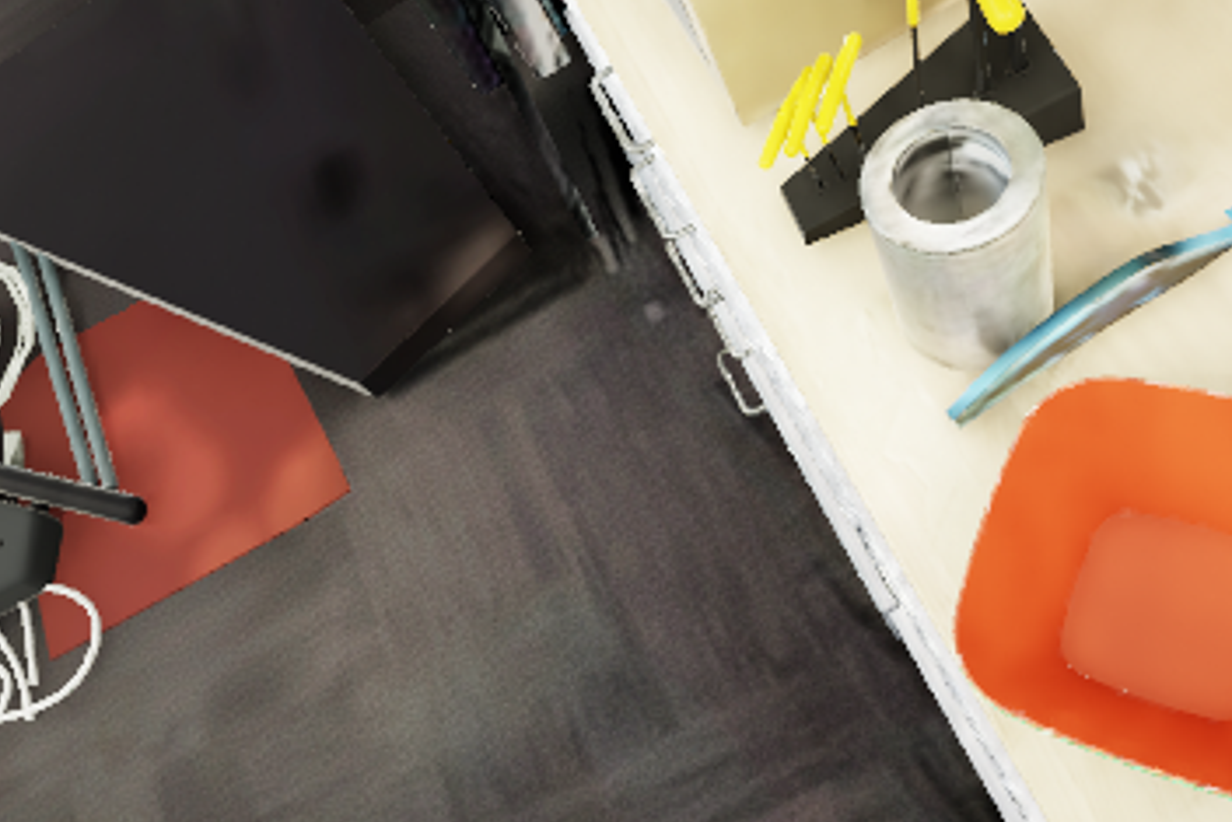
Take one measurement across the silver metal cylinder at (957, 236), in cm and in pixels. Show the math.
True size ≈ 9.6 cm
Edge pixels: (871, 241), (1049, 231)
Size in the image = √((1049 − 871)² + (241 − 231)²) = 178 px
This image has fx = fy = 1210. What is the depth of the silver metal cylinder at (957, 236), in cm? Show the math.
Depth = focal length × true size / size in the image = 1210 × 9.6 / 178 = 65.3 cm
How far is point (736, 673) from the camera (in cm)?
166.0
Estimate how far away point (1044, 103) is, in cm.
77.3
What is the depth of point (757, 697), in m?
1.637
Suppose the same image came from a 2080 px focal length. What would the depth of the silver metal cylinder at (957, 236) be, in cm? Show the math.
Depth = focal length × true size / size in the image = 2080 × 9.6 / 178 = 112.2 cm
